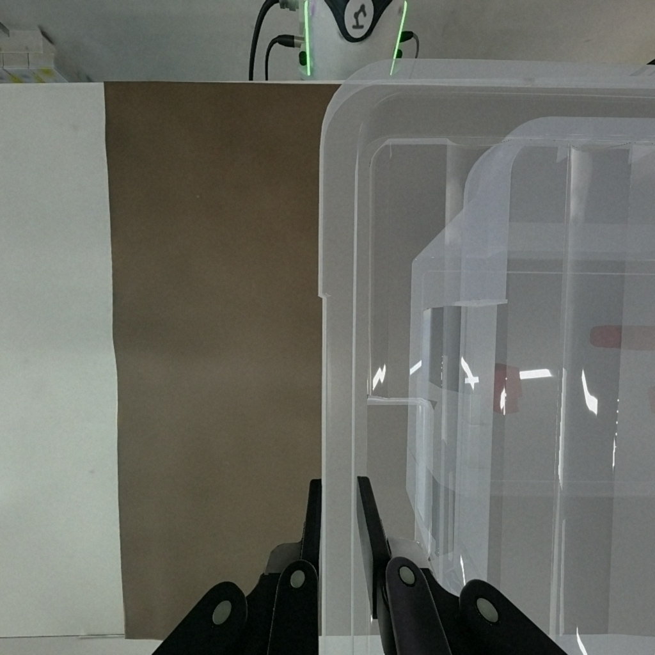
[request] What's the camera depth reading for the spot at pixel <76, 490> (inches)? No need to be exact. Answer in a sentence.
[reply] The camera sees the spot at pixel <76, 490> at a depth of 11 in.
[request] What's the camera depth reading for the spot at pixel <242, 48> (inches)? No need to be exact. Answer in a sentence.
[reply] The camera sees the spot at pixel <242, 48> at a depth of 26 in.
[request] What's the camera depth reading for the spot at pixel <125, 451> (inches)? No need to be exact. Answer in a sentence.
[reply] The camera sees the spot at pixel <125, 451> at a depth of 11 in.
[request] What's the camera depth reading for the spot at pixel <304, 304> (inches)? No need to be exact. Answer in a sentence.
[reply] The camera sees the spot at pixel <304, 304> at a depth of 11 in.
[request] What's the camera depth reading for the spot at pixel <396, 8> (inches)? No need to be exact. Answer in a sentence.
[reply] The camera sees the spot at pixel <396, 8> at a depth of 11 in.
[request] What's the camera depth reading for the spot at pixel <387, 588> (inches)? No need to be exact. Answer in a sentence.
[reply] The camera sees the spot at pixel <387, 588> at a depth of 2 in.
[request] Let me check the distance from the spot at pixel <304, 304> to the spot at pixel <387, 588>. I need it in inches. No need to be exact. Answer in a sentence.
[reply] Taking depth into account, the spot at pixel <304, 304> and the spot at pixel <387, 588> are 10 in apart.
